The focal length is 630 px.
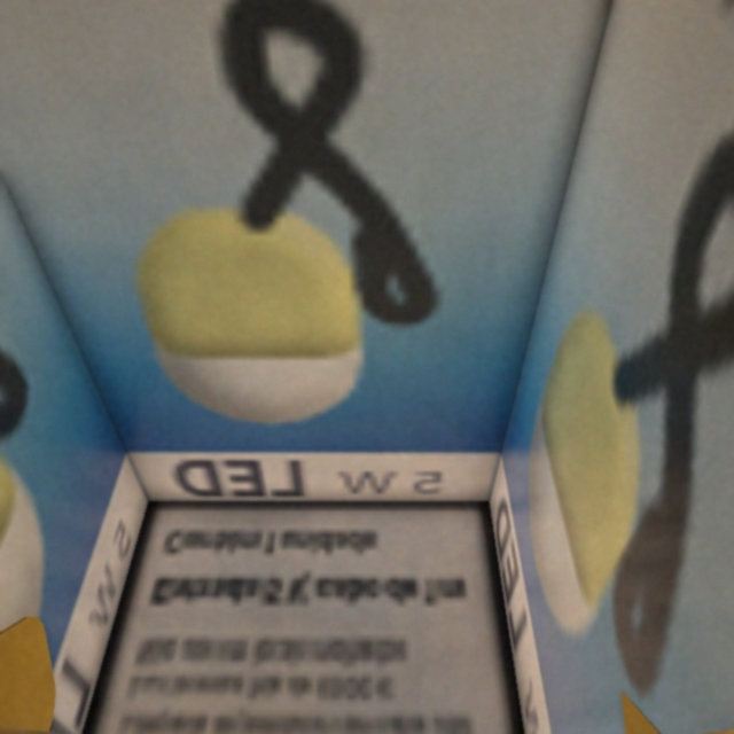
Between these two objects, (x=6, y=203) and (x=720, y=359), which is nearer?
(x=720, y=359)

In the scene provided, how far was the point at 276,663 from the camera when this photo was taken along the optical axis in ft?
0.302

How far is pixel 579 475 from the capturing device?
0.063 metres

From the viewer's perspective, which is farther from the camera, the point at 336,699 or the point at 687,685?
the point at 336,699

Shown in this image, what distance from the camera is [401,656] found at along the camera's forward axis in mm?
93

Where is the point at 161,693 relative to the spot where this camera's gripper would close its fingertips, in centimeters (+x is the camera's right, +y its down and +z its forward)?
(-2.1, 1.2, 1.3)

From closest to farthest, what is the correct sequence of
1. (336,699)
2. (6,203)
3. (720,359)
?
(720,359) → (6,203) → (336,699)

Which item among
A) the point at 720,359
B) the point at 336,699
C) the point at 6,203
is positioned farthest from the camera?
the point at 336,699

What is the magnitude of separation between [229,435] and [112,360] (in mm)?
21

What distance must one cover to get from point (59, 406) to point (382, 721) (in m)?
0.060

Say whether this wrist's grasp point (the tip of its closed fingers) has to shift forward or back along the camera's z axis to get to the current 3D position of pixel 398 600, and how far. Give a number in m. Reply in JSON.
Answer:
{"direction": "forward", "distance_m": 0.023}

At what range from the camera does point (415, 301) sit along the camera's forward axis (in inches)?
3.10

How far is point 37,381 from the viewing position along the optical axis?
0.074 metres

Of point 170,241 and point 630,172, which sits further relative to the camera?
point 170,241

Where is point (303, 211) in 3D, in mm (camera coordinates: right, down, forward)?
(-7, -17, 70)

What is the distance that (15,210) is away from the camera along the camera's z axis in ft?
0.228

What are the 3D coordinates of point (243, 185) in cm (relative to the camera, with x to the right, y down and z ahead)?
(-1.3, -1.9, 6.8)

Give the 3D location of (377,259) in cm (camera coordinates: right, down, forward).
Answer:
(0.1, -1.3, 7.4)

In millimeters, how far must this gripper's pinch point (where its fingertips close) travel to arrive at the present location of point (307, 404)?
33

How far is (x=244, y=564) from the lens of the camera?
0.103m

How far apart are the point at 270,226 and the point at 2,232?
28 mm

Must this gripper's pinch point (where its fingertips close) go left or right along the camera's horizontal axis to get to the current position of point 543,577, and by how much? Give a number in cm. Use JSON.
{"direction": "right", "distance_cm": 2.9}

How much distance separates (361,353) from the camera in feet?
0.280

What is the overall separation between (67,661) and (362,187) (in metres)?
0.070

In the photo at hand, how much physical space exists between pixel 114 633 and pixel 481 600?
0.056 metres

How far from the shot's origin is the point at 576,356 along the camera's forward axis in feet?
0.211

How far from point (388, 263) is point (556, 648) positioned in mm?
48
